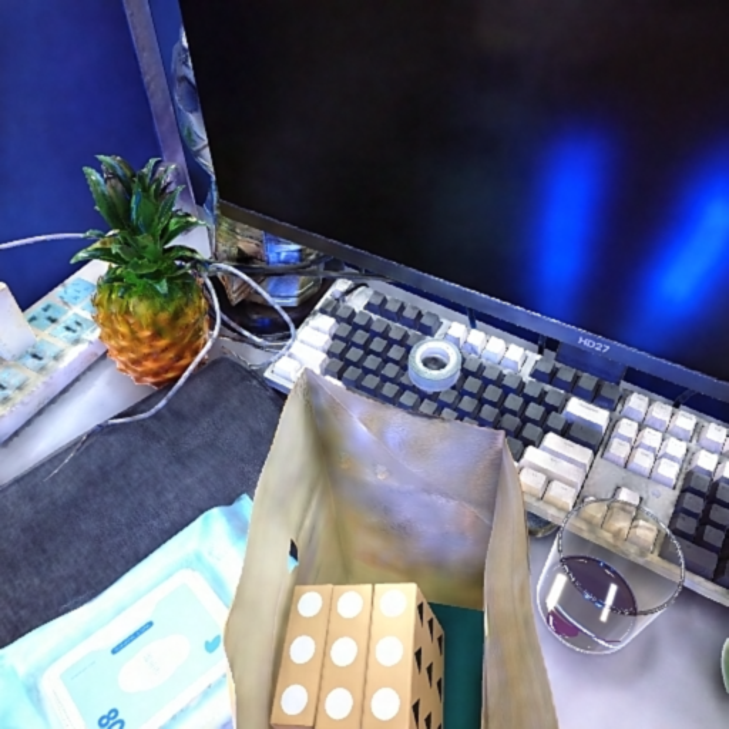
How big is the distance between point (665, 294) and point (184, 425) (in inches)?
15.40

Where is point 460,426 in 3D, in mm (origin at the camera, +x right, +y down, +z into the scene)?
(38, 24, 253)

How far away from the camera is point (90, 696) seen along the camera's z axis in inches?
14.85

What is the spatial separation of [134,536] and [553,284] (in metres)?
0.356

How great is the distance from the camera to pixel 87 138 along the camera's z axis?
645 millimetres

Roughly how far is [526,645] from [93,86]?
63.8cm

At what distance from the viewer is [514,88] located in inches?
13.02

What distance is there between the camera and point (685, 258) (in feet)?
1.141

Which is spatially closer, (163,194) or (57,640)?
(57,640)

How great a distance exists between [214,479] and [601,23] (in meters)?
0.409

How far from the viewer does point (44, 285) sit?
2.207 feet

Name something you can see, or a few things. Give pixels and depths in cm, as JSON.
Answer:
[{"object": "pineapple", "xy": [131, 311], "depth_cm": 53.2}, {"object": "drinking glass", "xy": [611, 598], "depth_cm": 47.4}]

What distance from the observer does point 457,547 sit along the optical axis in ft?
1.094

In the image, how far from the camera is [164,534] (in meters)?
0.490

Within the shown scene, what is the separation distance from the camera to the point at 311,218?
1.551ft

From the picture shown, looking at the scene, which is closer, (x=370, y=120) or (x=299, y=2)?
(x=299, y=2)

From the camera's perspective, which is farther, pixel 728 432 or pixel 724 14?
pixel 728 432

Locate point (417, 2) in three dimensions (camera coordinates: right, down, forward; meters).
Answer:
(0.027, -0.183, 0.325)
